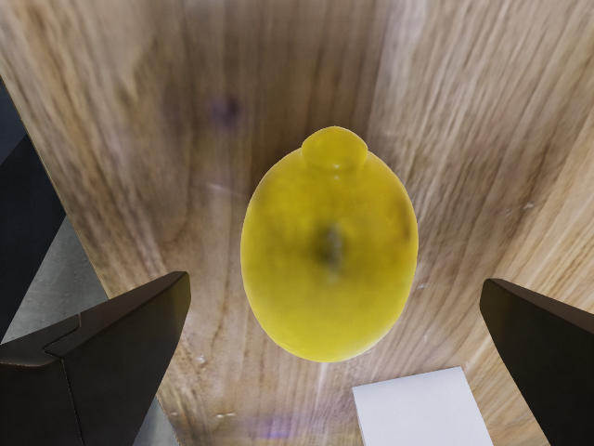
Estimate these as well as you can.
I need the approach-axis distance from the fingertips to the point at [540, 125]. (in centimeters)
4.4cm

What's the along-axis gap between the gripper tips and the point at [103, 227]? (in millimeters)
35mm

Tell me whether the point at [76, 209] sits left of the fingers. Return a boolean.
true

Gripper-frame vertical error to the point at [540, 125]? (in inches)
up 1.7in

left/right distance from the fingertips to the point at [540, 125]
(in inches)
right 3.0in

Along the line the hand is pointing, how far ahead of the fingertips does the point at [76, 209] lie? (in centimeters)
3.1cm

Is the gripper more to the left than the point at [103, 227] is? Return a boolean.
false

